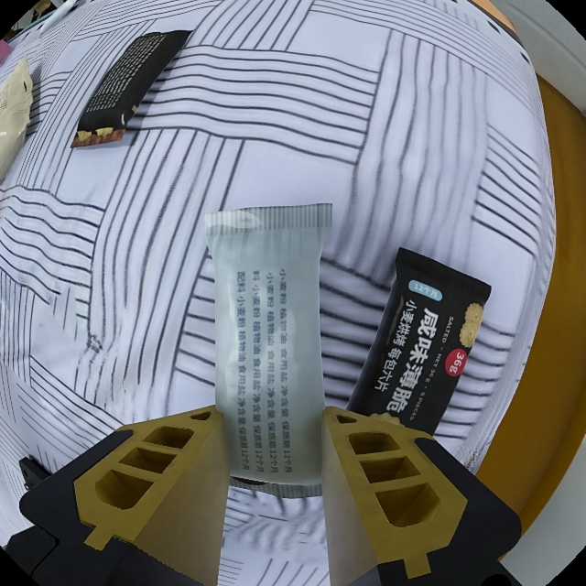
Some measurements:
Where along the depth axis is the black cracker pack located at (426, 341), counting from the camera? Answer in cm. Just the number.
11.1
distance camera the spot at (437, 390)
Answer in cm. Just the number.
11.5
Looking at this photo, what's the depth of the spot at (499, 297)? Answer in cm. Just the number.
12.2
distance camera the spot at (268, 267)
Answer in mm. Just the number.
74
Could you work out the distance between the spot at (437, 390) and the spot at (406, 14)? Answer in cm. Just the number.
26.1
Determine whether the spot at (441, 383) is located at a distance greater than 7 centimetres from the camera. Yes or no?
yes
